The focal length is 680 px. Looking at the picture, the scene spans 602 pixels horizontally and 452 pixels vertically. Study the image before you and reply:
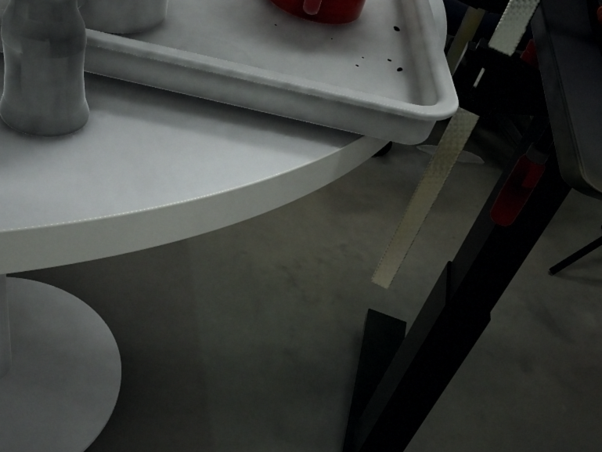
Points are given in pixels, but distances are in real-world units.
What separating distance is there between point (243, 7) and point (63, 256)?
26.4 centimetres

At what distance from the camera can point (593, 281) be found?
1583mm

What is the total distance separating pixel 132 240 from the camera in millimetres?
328

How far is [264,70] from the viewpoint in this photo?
14.96 inches

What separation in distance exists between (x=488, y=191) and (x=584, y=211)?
0.277 m

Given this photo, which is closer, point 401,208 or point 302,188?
point 302,188

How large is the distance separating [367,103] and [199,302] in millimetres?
916

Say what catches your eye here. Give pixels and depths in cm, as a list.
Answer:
- grey shaker [45,52]: 31.3 cm

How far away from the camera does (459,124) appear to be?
541mm

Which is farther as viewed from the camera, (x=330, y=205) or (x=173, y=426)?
(x=330, y=205)

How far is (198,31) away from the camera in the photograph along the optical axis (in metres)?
0.453

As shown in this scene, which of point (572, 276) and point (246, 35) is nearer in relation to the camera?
point (246, 35)

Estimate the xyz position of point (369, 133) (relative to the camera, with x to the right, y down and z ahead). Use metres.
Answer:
(0.042, -0.056, 0.409)

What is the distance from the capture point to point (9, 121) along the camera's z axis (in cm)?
33.8

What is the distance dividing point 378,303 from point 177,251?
41.4cm

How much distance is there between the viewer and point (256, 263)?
53.48 inches

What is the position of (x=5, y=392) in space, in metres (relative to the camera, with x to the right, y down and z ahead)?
(-0.433, 0.243, 0.986)

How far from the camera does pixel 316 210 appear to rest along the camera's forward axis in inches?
60.38
